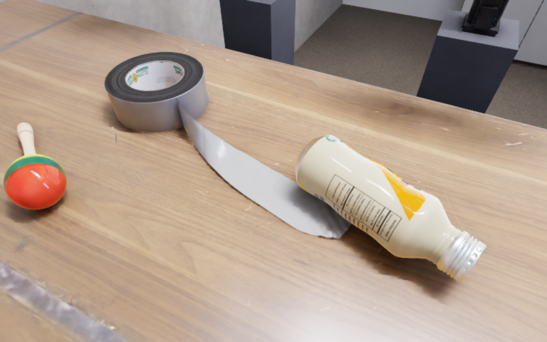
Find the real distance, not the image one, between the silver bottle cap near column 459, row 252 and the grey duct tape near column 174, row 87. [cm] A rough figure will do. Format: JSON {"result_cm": 38}
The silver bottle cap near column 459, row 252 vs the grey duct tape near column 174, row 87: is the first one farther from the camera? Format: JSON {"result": false}
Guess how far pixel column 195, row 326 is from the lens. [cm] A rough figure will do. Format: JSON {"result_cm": 29}
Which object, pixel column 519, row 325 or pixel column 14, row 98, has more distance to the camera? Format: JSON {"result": "pixel column 14, row 98"}
